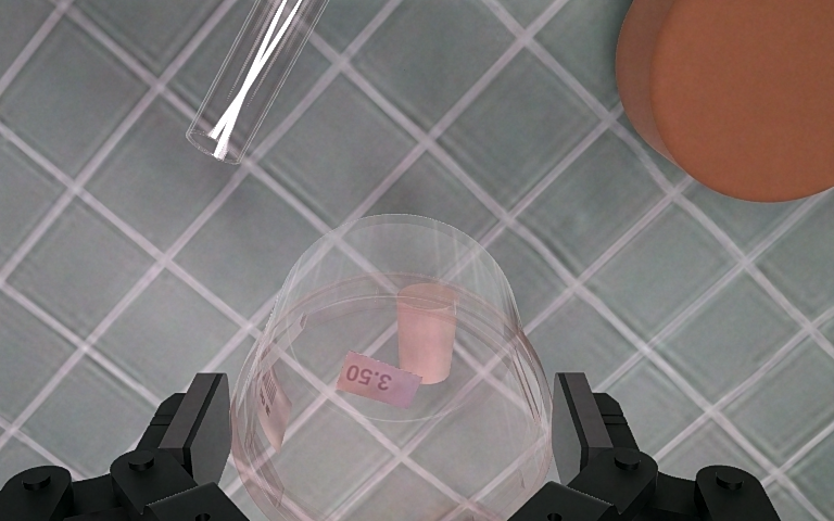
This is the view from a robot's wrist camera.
<question>By how much should the gripper move forward to bring its tips level with the clear rod?</question>
<answer>7.4cm</answer>
<question>Should the hand be moved left or right to match up with the clear rod?</question>
<answer>left</answer>
<question>To point my fingers straight at the clear rod, up or down in my image?</question>
<answer>up</answer>
